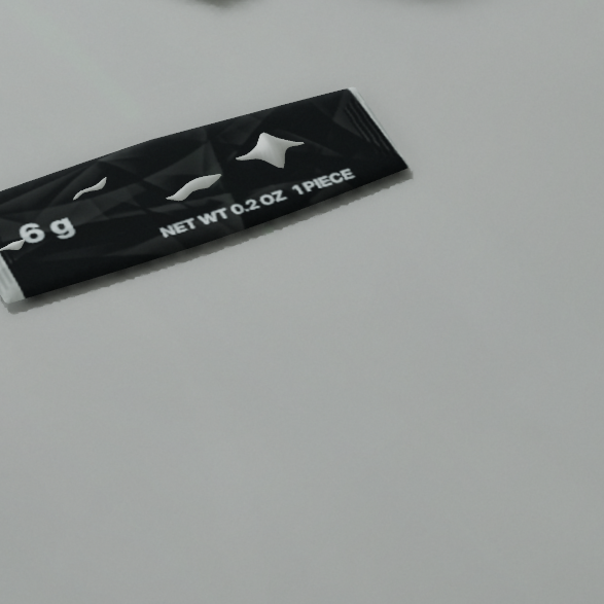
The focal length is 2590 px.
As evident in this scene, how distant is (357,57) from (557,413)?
0.138m

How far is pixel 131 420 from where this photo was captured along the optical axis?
60.5 centimetres

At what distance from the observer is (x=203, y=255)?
645 millimetres

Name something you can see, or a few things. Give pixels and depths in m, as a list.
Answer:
- flat black strip (187, 212): 0.652 m

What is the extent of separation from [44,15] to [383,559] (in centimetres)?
21.1

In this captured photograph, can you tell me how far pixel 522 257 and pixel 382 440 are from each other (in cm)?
7.2

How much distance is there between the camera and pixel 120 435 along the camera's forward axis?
1.974 ft

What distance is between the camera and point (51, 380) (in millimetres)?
614

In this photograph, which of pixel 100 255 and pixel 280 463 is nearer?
pixel 280 463

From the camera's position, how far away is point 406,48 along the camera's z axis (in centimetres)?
70.4

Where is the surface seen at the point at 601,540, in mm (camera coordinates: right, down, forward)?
(67, 54, 582)

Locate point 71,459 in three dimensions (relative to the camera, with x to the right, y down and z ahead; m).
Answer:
(-0.053, 0.036, 0.596)

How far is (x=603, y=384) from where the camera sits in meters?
0.616

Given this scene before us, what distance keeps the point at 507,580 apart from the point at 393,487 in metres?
0.037

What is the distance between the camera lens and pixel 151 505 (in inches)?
23.09

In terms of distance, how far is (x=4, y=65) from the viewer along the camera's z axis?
696 millimetres
